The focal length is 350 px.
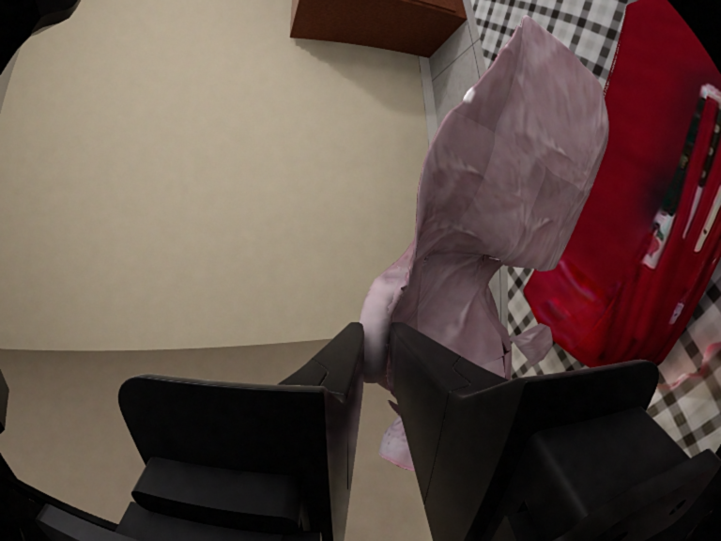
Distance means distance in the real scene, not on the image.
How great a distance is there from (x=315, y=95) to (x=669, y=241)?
1.821 metres

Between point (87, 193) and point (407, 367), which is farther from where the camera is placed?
point (87, 193)

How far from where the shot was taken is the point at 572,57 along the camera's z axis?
0.345 feet

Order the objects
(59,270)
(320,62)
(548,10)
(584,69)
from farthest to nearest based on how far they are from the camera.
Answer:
(320,62)
(59,270)
(548,10)
(584,69)

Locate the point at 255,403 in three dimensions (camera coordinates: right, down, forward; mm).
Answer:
(-12, 15, 36)

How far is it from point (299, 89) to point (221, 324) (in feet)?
4.158

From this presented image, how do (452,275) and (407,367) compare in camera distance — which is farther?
(452,275)

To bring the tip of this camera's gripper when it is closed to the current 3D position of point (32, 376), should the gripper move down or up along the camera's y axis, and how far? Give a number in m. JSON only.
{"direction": "down", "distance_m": 0.373}

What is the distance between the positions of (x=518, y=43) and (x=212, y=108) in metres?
1.791

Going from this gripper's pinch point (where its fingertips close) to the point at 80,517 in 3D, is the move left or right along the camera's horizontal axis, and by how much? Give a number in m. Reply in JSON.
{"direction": "left", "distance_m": 0.050}

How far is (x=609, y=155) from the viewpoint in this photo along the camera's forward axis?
8.00 inches

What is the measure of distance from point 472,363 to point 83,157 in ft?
6.489

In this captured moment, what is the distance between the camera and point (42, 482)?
1.101 ft

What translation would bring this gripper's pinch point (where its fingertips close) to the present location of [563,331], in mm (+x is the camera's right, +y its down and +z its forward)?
(175, 31, 153)

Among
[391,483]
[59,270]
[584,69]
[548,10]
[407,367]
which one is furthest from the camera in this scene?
[59,270]

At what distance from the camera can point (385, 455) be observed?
15.2 centimetres

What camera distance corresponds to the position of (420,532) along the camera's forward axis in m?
0.356

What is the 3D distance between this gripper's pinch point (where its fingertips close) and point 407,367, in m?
0.028

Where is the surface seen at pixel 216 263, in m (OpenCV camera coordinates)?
(-0.677, -0.033, 1.529)

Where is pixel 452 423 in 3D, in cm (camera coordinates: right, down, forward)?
(1.7, 2.8, 5.7)

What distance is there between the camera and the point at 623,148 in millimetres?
190

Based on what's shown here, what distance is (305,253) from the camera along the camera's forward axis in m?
1.662

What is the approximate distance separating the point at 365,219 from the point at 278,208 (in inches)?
17.56

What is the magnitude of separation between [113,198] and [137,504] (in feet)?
5.940

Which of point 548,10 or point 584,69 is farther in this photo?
point 548,10

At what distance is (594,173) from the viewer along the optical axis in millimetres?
140

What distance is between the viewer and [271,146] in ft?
5.279
